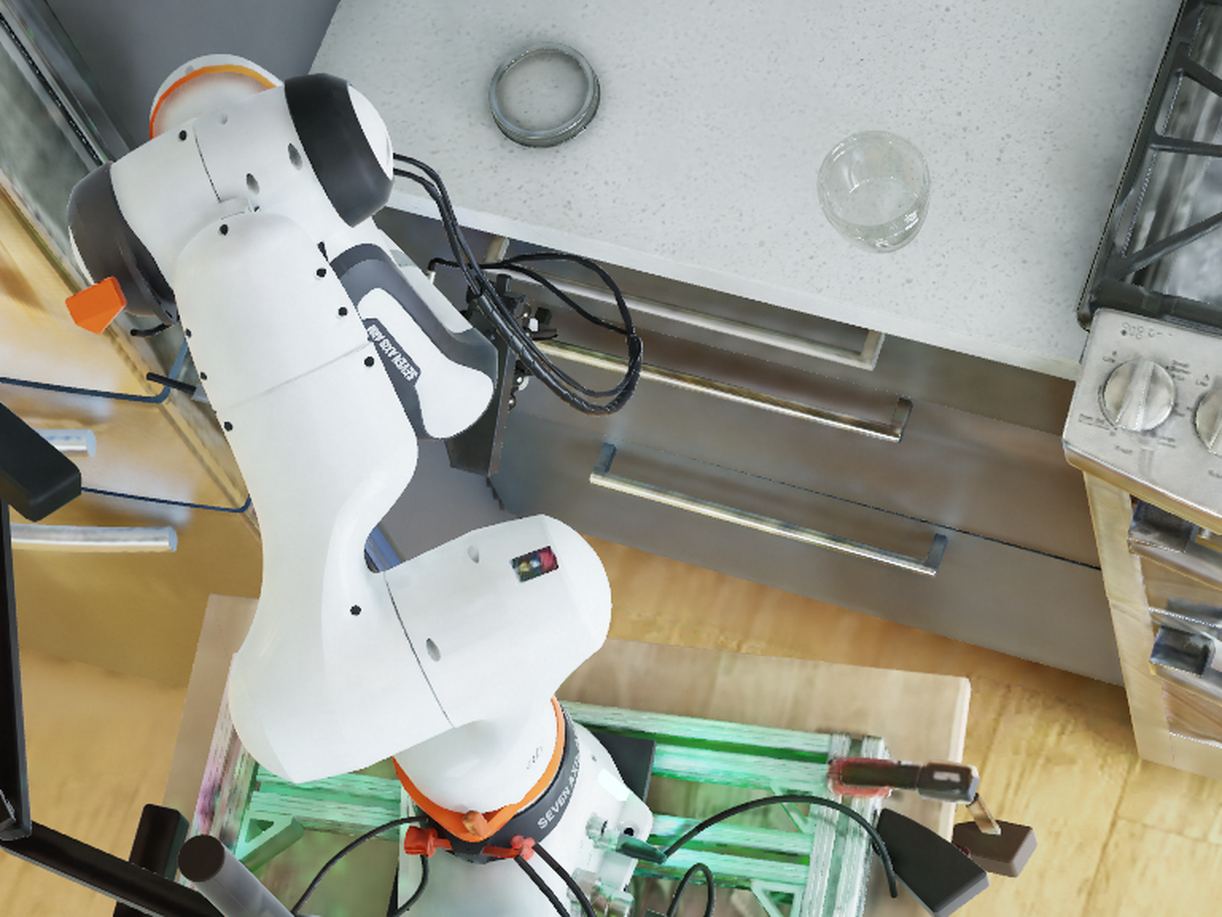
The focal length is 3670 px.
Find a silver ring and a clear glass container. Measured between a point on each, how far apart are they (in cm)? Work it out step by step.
Silver ring: at (592, 101), depth ≈ 288.0 cm
Clear glass container: at (883, 217), depth ≈ 280.3 cm
Gap across the image ≈ 24.3 cm
Depth gap = 288.0 - 280.3 = 7.7 cm
Total distance = sqrt(gap across the image^2 + depth gap^2) = sqrt(24.3^2 + 7.7^2) = 25.5 cm
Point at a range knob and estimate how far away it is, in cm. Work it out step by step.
Pixel: (1148, 387)
Opposite edges: (1107, 411), (1170, 380)
Apparent size = sqrt((1170 - 1107)^2 + (411 - 380)^2) = 70 px
Actual size ≈ 5.2 cm
Distance from the camera = focal length * actual size / apparent size = 3670 * 5.2 / 70 = 272.6 cm
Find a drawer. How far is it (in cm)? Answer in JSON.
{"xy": [774, 522], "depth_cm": 331.4}
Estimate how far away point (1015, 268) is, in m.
2.775
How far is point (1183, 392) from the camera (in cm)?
269.4
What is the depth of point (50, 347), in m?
2.845
